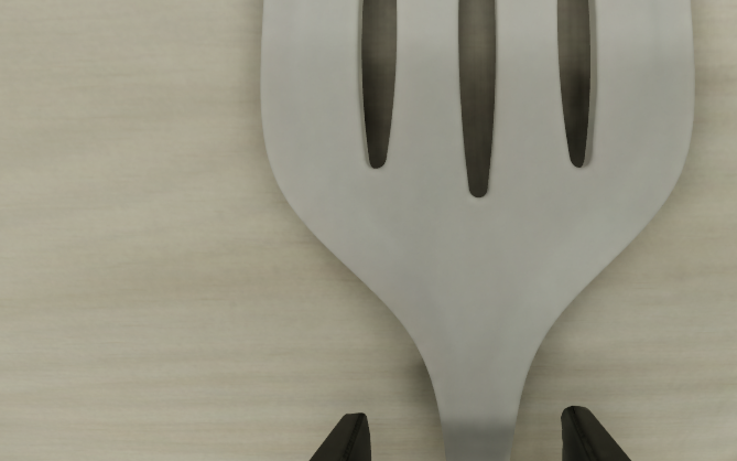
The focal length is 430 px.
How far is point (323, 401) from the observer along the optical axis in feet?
0.429

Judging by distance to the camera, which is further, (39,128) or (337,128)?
(39,128)

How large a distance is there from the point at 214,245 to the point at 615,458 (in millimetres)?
101

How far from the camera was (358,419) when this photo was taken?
0.309 ft

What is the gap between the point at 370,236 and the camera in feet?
0.271

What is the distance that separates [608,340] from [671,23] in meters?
0.078

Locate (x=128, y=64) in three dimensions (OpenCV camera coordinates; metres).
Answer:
(-0.050, -0.036, 0.103)

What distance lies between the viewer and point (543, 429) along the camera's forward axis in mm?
121

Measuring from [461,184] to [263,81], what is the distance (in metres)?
0.040

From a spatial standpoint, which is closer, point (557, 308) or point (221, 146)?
point (557, 308)

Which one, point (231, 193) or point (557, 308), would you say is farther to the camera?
point (231, 193)

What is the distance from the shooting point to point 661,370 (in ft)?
0.351

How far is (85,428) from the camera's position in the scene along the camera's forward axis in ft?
0.491

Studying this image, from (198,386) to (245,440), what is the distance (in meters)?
0.023

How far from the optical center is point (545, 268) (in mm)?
77

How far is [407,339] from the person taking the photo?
118 millimetres

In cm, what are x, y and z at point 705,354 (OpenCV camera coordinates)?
(9.2, 3.4, 10.3)
